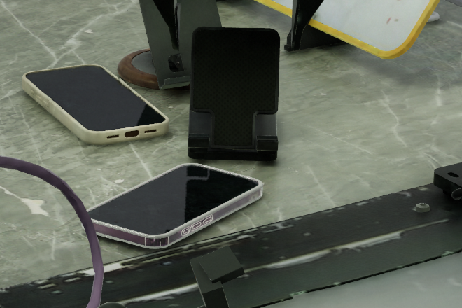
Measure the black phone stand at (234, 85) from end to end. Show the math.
Physical span ~ 10.4 cm
Edge pixels: (232, 160), (236, 28)
Span in the image = sqrt((236 - 232)**2 + (160 - 28)**2) = 132 px
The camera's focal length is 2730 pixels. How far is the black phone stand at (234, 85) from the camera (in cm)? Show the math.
Depth = focal length * physical span / span in the image = 2730 * 10.4 / 132 = 215.1 cm
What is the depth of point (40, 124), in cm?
222.2
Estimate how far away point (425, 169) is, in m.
2.155
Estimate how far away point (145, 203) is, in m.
2.039
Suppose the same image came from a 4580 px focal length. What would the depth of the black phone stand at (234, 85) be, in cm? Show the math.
Depth = focal length * physical span / span in the image = 4580 * 10.4 / 132 = 360.8 cm
